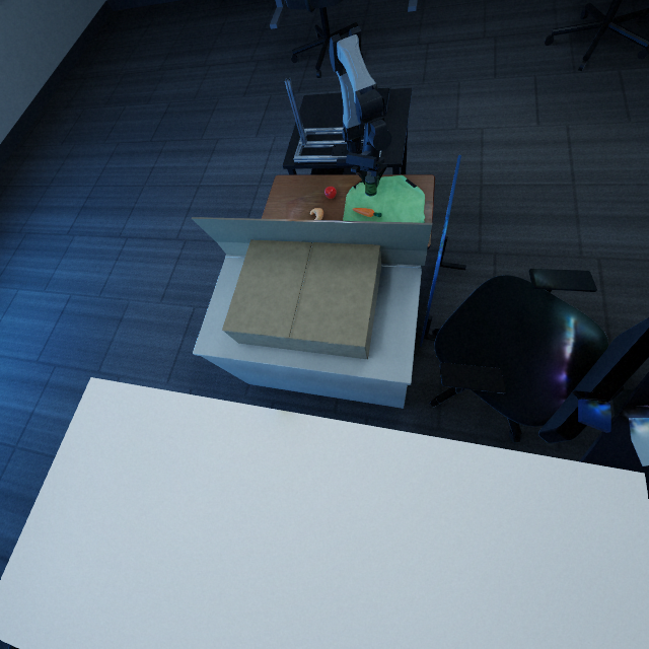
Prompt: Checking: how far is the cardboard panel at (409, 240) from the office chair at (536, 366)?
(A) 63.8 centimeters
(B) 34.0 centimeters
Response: (A) 63.8 centimeters

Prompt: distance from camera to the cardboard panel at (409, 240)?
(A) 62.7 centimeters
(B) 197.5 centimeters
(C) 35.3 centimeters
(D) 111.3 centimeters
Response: (D) 111.3 centimeters

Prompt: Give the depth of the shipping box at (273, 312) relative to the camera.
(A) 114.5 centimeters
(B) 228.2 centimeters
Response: (A) 114.5 centimeters

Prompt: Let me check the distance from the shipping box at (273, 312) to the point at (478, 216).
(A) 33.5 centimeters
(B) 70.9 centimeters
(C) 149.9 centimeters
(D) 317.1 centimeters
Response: (C) 149.9 centimeters

